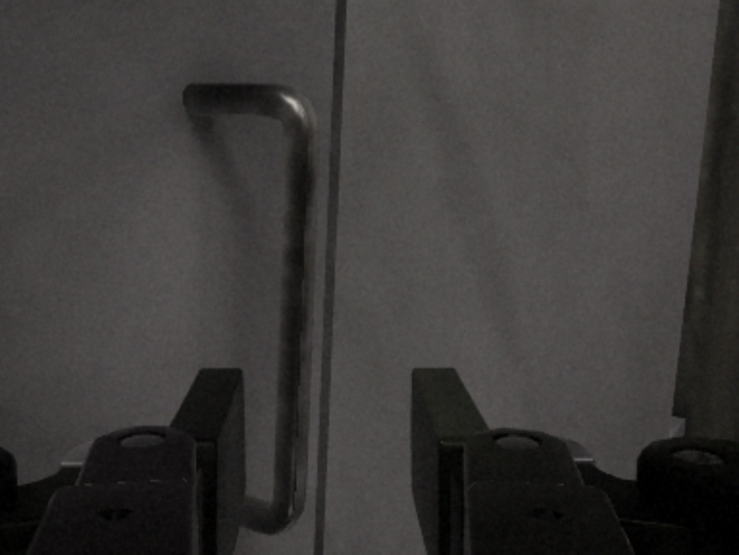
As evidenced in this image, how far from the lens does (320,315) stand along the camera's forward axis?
0.256 meters

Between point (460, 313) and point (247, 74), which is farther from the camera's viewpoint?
point (460, 313)

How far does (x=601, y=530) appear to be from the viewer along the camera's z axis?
0.211 ft

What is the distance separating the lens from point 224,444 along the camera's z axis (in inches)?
4.36

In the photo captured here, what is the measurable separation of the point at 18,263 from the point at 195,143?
5.5 centimetres

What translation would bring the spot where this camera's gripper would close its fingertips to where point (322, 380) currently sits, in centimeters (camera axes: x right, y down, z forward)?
(-0.8, 0.7, 12.5)

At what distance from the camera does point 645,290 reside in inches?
24.35

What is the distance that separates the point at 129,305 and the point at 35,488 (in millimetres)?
96

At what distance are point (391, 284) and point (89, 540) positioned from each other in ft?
0.763

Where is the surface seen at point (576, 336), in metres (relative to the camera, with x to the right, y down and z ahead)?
(0.116, 0.033, 0.486)

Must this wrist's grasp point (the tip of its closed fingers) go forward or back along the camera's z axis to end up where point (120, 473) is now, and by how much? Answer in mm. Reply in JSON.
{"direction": "back", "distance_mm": 58}

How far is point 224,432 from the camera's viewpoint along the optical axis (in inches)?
4.36

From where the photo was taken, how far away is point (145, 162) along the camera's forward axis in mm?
186

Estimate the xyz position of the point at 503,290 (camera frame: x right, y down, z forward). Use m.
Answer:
(0.059, 0.005, 0.381)

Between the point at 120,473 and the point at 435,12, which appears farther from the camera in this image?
the point at 435,12

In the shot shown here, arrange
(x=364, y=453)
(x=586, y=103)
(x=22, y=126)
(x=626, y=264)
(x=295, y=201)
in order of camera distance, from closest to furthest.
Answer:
(x=22, y=126), (x=295, y=201), (x=364, y=453), (x=586, y=103), (x=626, y=264)

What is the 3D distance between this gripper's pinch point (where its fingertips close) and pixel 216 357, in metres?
0.081

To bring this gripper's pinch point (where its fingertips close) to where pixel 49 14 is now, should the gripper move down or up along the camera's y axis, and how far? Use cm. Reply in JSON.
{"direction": "up", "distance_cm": 7.5}

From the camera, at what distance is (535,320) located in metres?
0.424

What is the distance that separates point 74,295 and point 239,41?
0.250 feet

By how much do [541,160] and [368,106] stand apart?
0.523 ft

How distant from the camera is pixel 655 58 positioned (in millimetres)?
556

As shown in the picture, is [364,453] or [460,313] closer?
[364,453]

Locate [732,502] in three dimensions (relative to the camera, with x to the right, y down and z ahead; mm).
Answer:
(34, 21, 83)

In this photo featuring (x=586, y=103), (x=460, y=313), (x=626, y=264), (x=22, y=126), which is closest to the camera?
(x=22, y=126)

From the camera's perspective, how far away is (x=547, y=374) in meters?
0.451

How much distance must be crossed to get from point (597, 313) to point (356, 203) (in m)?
0.292
